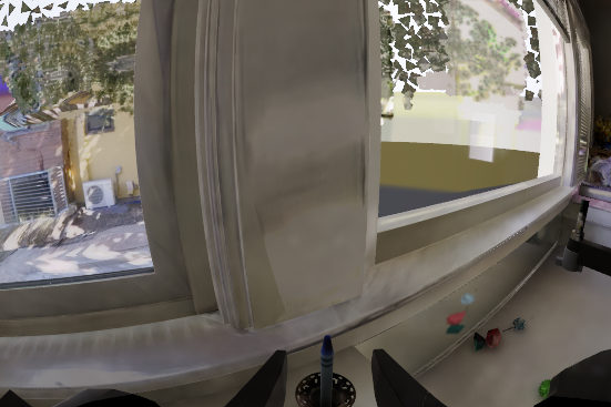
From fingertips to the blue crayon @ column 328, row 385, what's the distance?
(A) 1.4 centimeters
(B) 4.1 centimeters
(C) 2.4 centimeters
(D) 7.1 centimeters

(D)

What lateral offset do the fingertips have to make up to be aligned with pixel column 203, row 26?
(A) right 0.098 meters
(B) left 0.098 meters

(B)

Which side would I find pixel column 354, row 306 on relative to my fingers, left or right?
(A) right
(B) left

(A)

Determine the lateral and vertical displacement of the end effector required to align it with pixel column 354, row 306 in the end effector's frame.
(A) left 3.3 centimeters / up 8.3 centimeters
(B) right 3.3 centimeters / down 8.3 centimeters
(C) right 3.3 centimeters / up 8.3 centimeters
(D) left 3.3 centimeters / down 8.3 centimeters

(B)

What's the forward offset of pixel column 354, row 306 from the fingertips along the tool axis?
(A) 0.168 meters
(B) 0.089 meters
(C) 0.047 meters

(A)

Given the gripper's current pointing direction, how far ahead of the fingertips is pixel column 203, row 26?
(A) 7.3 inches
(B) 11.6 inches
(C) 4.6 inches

(C)

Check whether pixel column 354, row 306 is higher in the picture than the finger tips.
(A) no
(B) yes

(B)

